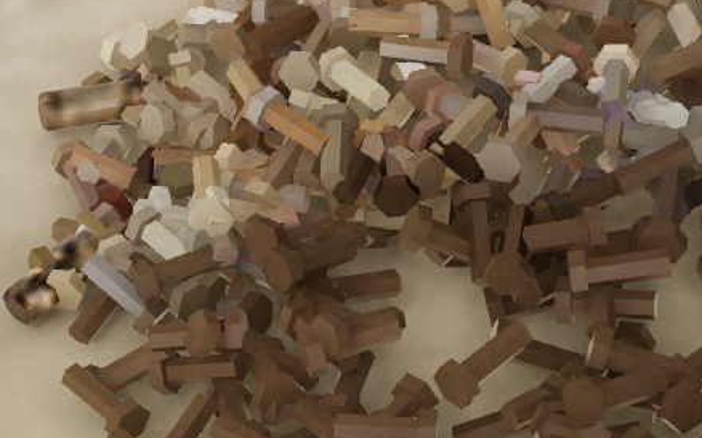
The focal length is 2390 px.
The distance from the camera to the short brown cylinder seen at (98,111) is 34.3 centimetres.
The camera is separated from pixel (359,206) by 31.3 centimetres.
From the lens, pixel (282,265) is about 29.4 centimetres away.
